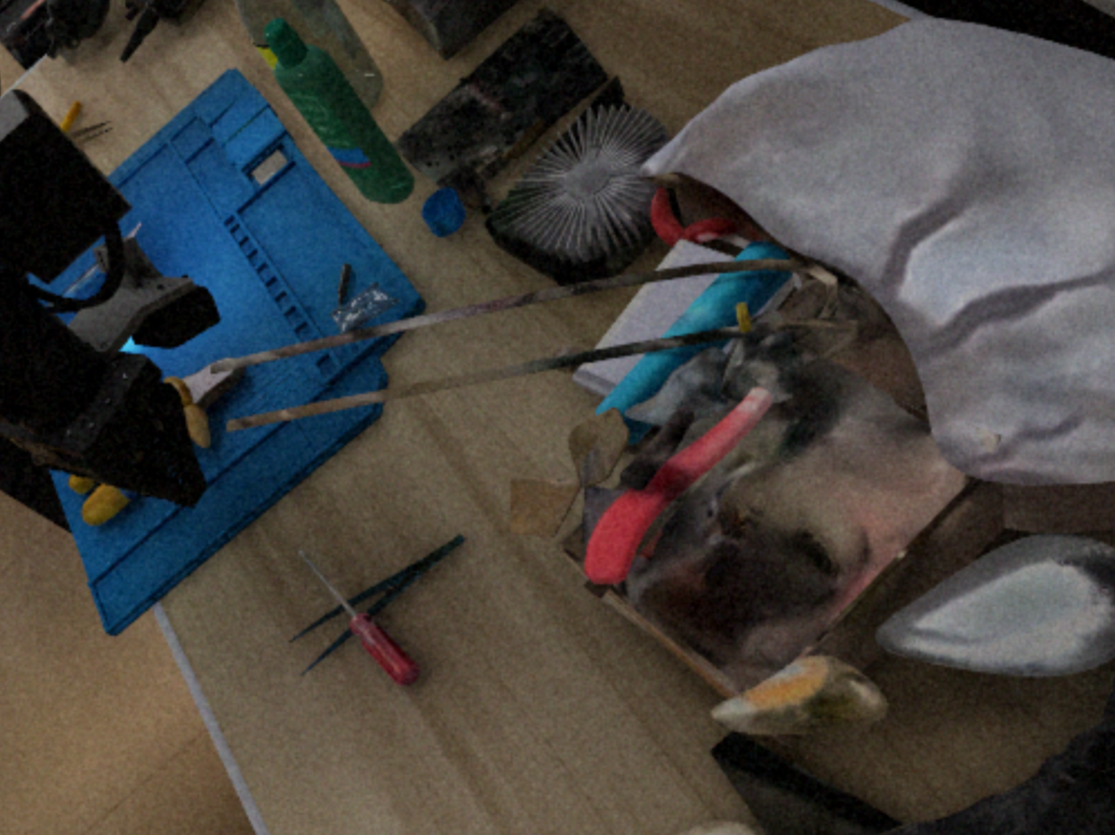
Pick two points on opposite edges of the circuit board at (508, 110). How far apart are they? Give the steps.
Actual span ≈ 14.1 cm
Endpoints: (434, 185), (579, 40)
Span in the image = √((579 - 434)² + (185 - 40)²) = 205 px
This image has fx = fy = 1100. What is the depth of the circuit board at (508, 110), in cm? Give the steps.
Depth = focal length · actual span / span in the image = 1100 · 14.1 / 205 = 75.7 cm
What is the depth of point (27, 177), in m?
0.52
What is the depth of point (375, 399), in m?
0.54
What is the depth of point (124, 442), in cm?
59.0
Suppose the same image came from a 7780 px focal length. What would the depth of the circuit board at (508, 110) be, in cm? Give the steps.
Depth = focal length · actual span / span in the image = 7780 · 14.1 / 205 = 535.1 cm
